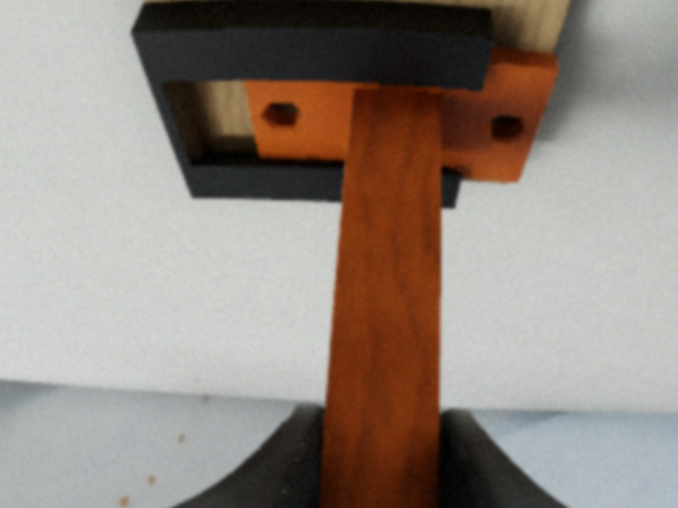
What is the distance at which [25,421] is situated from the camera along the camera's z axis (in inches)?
17.17

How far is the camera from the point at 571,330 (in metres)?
0.294

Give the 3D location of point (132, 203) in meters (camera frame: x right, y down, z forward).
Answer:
(-0.074, -0.019, 0.223)

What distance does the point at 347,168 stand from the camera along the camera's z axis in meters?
0.133

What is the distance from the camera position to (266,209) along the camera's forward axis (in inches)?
8.75

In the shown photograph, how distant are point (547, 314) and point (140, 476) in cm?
28.8

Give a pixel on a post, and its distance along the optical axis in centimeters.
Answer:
(377, 306), 11.8 centimeters

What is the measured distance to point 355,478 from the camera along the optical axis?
0.338 feet

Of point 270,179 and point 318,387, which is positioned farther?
point 318,387

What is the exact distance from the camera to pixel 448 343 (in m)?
0.319

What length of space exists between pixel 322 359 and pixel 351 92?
0.228 metres

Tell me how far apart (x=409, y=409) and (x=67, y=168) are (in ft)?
0.503

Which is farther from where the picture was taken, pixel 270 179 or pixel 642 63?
pixel 270 179

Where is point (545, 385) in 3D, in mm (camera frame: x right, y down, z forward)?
(125, 78, 369)

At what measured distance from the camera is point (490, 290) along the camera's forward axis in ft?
0.865

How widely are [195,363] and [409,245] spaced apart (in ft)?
0.910

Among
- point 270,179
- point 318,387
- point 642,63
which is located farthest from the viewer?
point 318,387

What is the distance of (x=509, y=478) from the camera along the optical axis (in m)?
0.086
